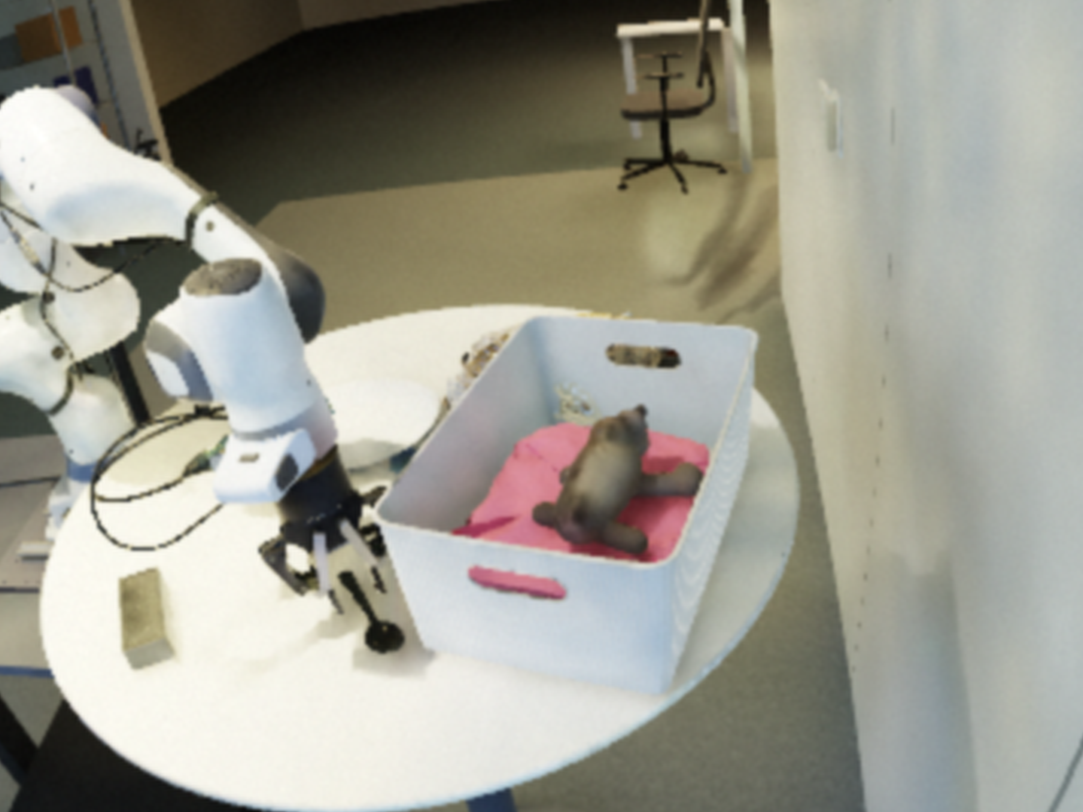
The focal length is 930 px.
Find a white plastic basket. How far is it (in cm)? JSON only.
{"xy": [707, 399], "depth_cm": 101.8}
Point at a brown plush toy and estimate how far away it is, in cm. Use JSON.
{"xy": [594, 466], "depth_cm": 81.2}
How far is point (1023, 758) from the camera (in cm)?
80.4
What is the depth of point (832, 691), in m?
2.027
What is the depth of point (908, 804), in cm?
133.8
